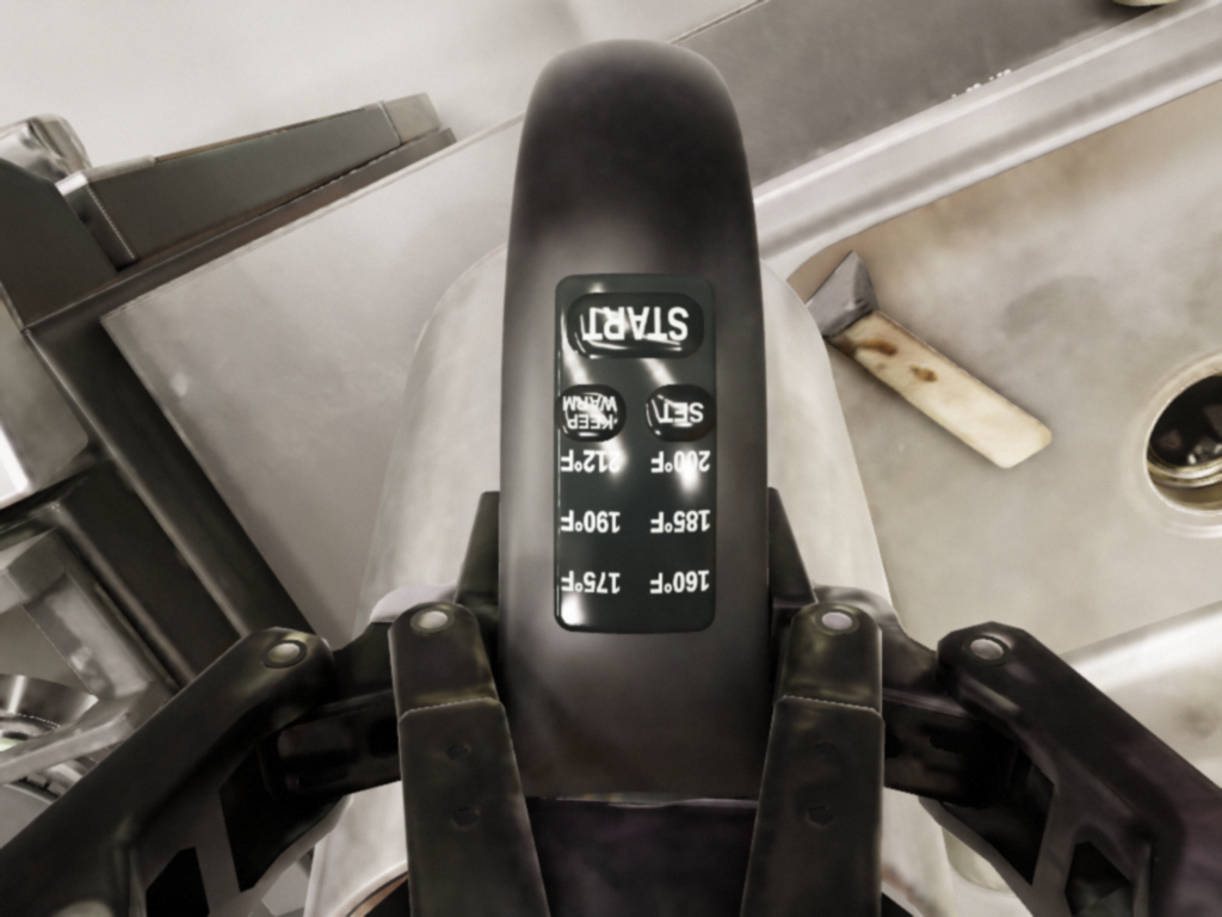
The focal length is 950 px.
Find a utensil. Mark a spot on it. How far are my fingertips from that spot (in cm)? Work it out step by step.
Where the fingertips would meet: at (628, 533), depth ≈ 17.4 cm
Utensil: at (841, 305), depth ≈ 49.1 cm
Ahead = object depth − fingertip depth = 49.1 − 17.4 = 31.7 cm
Right of the fingertips ≈ 11.6 cm
Down from the fingertips ≈ -9.3 cm
Straight-line distance = √(ahead² + right² + down²) = √(31.7² + 11.6² + (-9.3)²) = 35.0 cm
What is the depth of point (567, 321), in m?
0.131
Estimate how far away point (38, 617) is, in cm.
32.8
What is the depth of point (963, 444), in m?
0.532
